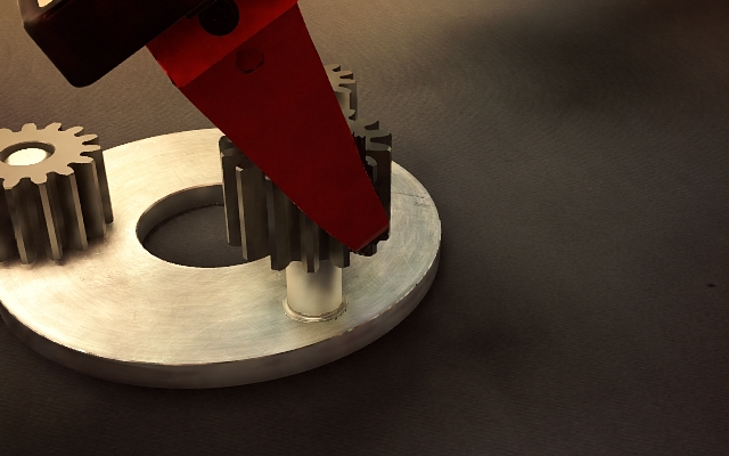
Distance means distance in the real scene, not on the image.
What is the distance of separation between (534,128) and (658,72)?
0.284ft

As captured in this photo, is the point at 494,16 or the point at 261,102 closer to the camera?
the point at 261,102

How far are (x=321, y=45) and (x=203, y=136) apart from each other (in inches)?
4.84

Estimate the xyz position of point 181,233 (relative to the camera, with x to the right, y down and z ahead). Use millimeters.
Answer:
(-59, 2, 300)

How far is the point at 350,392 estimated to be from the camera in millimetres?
234

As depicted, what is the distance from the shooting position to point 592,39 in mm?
451

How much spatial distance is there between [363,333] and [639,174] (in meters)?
0.139

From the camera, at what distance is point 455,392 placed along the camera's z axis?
234 millimetres

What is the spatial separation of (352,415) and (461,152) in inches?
5.80

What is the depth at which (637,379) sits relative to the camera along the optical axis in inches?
9.40

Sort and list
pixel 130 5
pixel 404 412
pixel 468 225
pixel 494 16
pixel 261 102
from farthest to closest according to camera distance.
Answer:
pixel 494 16, pixel 468 225, pixel 404 412, pixel 261 102, pixel 130 5

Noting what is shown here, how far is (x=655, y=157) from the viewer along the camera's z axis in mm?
344

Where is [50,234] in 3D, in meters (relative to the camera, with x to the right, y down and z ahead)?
(-0.089, 0.002, 0.264)

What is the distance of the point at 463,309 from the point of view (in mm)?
264

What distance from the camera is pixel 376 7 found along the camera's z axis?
1.618ft

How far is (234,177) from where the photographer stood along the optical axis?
0.728ft

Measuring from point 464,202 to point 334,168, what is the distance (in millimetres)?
128

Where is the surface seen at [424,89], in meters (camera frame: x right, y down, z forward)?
(0.026, -0.059, 0.399)

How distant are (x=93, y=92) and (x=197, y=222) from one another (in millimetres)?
123

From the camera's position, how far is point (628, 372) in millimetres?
241

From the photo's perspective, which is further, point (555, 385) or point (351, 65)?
point (351, 65)

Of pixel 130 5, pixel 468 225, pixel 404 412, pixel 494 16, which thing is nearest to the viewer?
pixel 130 5
